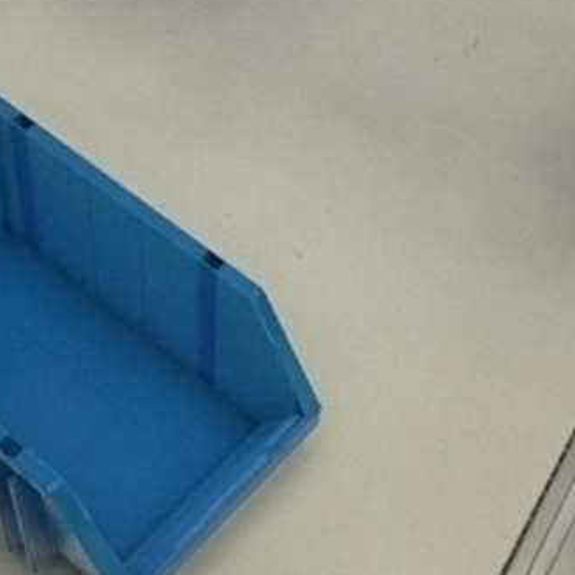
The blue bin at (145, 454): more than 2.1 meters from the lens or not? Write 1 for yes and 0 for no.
0
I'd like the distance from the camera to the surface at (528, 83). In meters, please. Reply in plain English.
The surface at (528, 83) sits about 1.034 meters away.
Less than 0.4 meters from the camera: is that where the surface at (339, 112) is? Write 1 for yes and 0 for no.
0
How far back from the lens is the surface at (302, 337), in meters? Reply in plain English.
Depth: 0.925 meters.
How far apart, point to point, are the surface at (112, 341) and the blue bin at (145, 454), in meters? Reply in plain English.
The distance is about 0.074 meters.
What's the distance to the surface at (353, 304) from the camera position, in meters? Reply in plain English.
About 0.939 meters from the camera.
